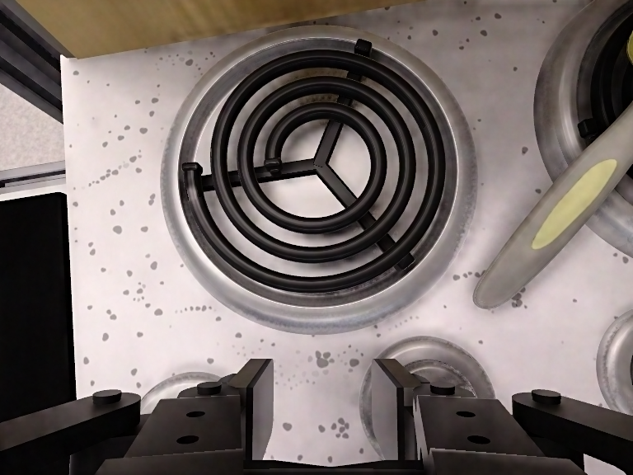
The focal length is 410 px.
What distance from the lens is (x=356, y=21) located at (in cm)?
19.1

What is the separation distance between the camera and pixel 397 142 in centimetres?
16.2

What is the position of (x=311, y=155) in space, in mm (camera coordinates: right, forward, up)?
(-2, 176, 35)

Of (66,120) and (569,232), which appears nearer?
(569,232)

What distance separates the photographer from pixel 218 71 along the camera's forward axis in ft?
0.58

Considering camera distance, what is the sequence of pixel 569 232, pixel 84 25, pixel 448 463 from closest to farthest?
1. pixel 448 463
2. pixel 569 232
3. pixel 84 25

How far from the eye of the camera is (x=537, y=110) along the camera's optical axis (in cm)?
17.7

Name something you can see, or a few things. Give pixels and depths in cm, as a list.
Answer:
- grey yellow-green utensil (601, 158): 15.4 cm

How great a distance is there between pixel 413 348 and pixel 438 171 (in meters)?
0.07

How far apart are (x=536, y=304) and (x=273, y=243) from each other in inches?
4.32

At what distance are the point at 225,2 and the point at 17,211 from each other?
270 millimetres

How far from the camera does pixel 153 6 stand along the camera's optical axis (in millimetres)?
170

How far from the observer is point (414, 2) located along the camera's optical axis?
191 mm

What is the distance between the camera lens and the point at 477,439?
4.8cm

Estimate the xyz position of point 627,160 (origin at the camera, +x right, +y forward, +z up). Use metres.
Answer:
(0.115, 0.151, 0.028)

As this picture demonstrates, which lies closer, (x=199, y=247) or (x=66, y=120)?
(x=199, y=247)

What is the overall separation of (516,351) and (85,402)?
15.2 centimetres

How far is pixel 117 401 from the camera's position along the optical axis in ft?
0.26
